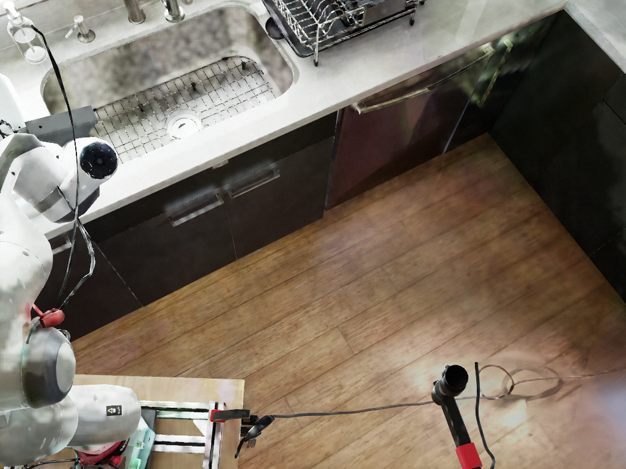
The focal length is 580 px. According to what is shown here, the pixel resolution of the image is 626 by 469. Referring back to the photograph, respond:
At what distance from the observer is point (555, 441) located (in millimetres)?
2188

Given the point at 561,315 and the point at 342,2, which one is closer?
the point at 342,2

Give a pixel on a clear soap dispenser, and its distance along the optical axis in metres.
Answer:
(30, 41), 1.596 metres

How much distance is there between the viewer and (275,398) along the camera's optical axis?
220.3 centimetres

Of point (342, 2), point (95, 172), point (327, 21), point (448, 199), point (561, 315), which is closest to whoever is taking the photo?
point (95, 172)

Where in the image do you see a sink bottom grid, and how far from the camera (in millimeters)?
(243, 68), 1993 millimeters

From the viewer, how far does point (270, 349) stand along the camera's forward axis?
2.278 meters

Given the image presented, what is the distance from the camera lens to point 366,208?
255.5 cm

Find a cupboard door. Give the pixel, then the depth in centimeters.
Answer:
[261,217], 209.3 centimeters

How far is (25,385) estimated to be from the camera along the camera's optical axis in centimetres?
74.9

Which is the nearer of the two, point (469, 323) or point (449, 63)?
point (449, 63)

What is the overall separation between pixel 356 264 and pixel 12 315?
1.764 metres

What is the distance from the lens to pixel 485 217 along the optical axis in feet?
8.419

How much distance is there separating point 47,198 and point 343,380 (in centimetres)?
149.2

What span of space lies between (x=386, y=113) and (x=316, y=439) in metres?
1.213

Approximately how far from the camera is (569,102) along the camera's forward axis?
82.56 inches

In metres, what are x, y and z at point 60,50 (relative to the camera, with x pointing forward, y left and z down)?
(1.694, 0.742, -0.542)

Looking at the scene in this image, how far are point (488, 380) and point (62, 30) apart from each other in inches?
76.63

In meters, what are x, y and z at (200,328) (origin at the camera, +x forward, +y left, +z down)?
(2.300, 0.450, 0.375)

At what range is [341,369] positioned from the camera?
2.260 meters
